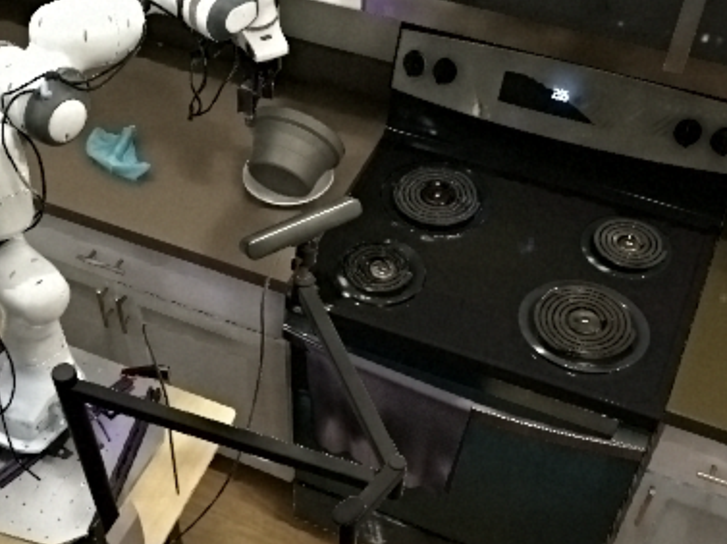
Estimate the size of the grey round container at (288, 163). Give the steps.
Real size ≈ 18.3 cm
Opposite edges: (250, 133), (327, 171)
Apparent size = sqrt((327 - 250)^2 + (171 - 133)^2) = 86 px
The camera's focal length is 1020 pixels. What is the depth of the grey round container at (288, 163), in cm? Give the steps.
Depth = focal length * real size / apparent size = 1020 * 18.3 / 86 = 217.0 cm
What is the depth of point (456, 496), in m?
2.332
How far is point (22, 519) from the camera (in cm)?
186.9
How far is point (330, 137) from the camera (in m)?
2.118
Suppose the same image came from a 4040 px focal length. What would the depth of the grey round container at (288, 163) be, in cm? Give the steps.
Depth = focal length * real size / apparent size = 4040 * 18.3 / 86 = 859.7 cm
